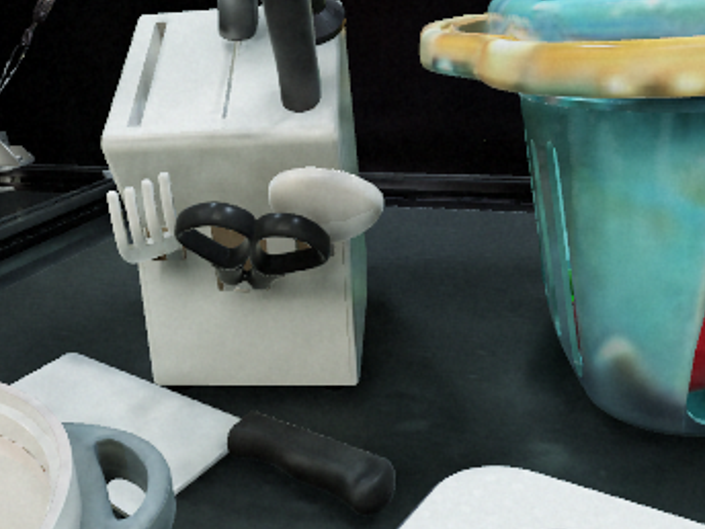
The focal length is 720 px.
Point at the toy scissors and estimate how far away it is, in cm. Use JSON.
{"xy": [251, 249], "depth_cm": 20.7}
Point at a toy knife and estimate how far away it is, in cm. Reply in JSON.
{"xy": [302, 60], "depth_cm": 19.7}
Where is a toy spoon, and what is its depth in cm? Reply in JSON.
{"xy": [312, 193], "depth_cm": 19.0}
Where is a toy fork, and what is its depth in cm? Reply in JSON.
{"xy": [162, 240], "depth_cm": 21.5}
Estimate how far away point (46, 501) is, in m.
0.162
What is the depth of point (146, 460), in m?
0.151
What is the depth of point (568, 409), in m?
0.246
